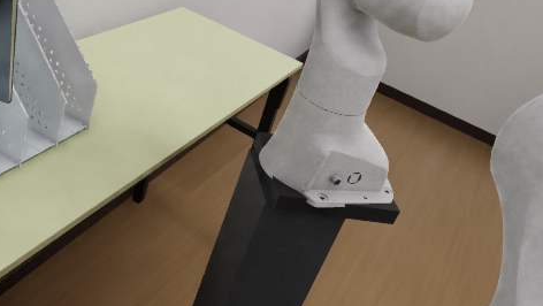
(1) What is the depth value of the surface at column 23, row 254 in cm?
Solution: roughly 73.5 cm
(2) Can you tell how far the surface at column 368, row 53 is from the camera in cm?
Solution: roughly 83.4 cm
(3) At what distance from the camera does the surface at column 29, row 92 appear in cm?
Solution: roughly 91.8 cm
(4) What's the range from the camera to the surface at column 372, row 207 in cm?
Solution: roughly 94.2 cm
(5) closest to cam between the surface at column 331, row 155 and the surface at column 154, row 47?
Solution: the surface at column 331, row 155
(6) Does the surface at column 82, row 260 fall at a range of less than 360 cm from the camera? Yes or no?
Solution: yes
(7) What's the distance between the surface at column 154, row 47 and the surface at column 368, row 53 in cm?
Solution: roughly 68.9 cm
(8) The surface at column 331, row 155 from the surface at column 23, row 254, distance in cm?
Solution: roughly 45.1 cm
